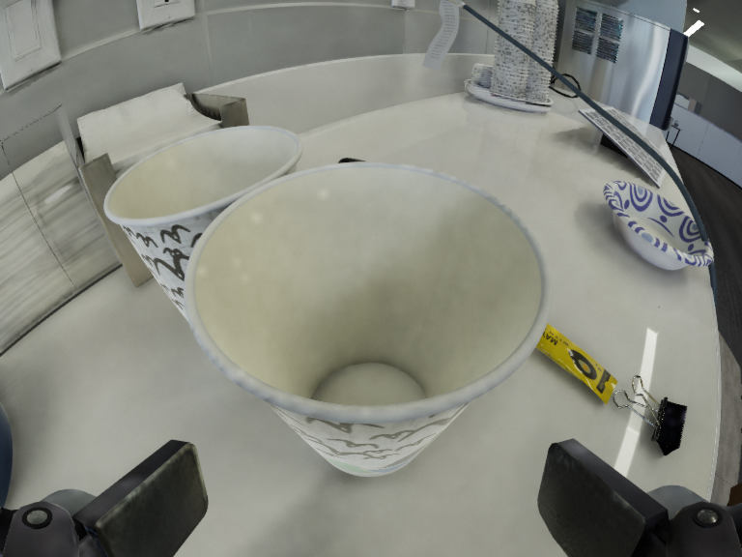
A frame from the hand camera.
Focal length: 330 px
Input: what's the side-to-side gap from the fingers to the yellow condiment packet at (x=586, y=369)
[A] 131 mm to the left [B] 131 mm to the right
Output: B
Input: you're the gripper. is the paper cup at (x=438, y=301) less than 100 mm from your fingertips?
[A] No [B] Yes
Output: B
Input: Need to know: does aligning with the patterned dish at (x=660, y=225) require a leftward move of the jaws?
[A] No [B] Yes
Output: A
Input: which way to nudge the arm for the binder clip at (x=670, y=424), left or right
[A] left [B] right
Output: B
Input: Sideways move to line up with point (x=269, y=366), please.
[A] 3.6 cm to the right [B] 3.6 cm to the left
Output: B
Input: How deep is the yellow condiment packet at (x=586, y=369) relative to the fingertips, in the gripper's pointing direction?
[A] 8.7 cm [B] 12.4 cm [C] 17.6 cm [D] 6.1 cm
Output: A
